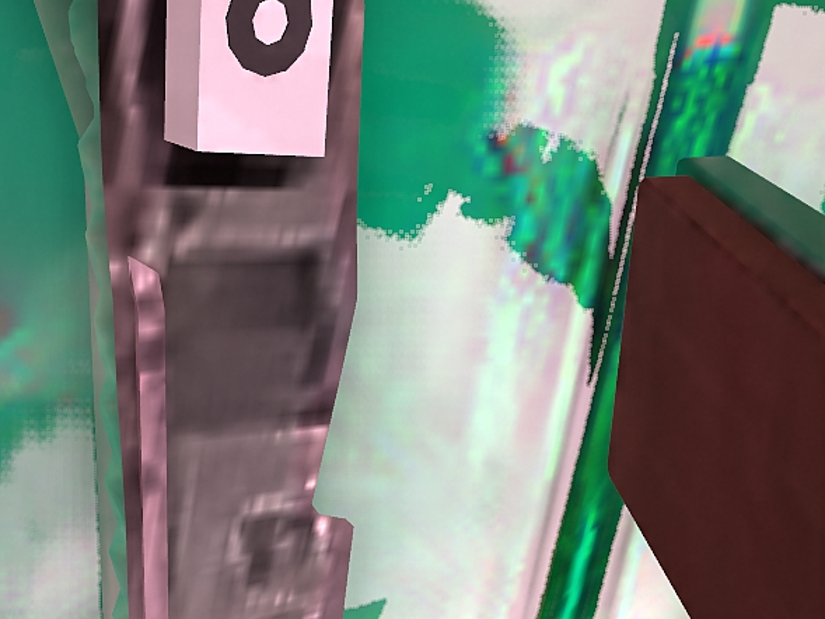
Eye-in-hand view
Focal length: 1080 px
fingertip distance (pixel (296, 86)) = 0.02 metres
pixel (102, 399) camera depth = 0.10 metres
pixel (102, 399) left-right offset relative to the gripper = left: 0.01 metres
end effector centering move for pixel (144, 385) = left: 0.01 metres and down: 0.01 metres
